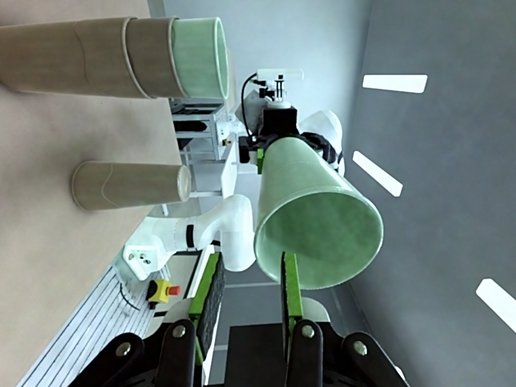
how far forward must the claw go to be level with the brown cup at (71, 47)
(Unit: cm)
16.7 cm.
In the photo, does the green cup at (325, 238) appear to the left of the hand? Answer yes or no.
No.
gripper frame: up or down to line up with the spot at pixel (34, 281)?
Down.
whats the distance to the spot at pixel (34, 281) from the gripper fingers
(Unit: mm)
338 mm.
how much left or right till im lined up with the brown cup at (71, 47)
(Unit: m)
Left: 0.197 m.
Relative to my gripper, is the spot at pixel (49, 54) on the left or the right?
Left.
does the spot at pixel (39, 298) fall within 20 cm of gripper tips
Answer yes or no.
No.
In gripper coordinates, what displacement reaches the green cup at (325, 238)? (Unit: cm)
Right: 6.2 cm, down: 3.2 cm, forward: 6.2 cm.
